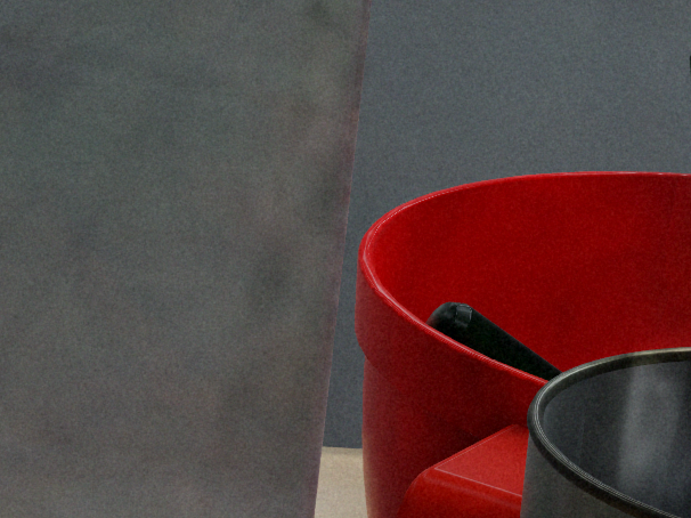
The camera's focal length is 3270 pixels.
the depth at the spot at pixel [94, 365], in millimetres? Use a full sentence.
From the viewpoint of this photo, the spot at pixel [94, 365] is 441 millimetres away.
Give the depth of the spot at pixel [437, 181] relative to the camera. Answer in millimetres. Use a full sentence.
In this image, the depth of the spot at pixel [437, 181] is roughly 1961 millimetres.
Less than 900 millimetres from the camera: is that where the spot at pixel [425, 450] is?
Yes
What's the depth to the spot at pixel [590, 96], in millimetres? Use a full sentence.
In camera coordinates, the spot at pixel [590, 96] has a depth of 1899 millimetres.
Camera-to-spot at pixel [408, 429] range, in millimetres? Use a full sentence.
In this image, the depth of the spot at pixel [408, 429] is roughly 462 millimetres.
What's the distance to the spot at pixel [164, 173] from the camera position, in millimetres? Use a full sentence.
Seen from the camera, the spot at pixel [164, 173] lies at a depth of 434 millimetres.
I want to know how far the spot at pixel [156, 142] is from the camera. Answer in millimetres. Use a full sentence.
The z-distance from the camera to the spot at pixel [156, 142] is 433 millimetres.
